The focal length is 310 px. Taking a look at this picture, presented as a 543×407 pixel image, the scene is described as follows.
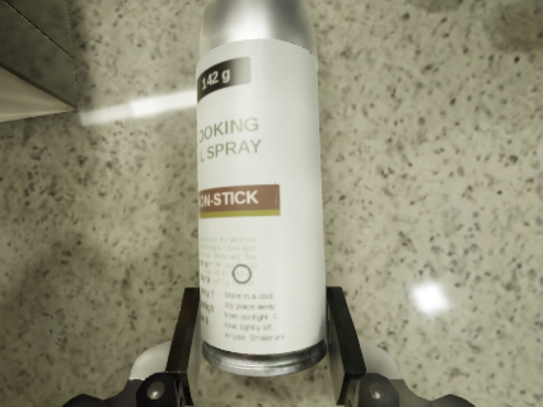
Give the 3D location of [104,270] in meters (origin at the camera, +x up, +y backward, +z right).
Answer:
(-0.039, -0.172, -0.097)

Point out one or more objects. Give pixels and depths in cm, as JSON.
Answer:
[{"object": "small cooking oil spray can", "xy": [258, 328], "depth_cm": 10.4}]

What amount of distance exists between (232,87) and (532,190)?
180 mm

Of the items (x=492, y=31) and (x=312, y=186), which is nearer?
(x=312, y=186)

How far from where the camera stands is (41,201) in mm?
173

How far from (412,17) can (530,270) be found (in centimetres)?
16.0

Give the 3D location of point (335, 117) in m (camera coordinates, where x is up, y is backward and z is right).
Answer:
(0.050, -0.180, 0.037)

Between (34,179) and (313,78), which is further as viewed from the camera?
(34,179)

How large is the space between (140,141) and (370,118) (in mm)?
135

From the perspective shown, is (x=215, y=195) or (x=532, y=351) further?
(x=532, y=351)

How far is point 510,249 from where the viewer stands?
180mm

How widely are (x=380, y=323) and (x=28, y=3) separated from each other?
0.760ft

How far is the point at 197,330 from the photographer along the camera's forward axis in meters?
0.12

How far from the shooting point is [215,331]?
0.11m

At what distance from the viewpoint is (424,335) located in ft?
0.58

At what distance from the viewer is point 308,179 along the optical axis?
0.379ft

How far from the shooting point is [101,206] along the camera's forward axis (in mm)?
174

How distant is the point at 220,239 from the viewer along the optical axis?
110mm
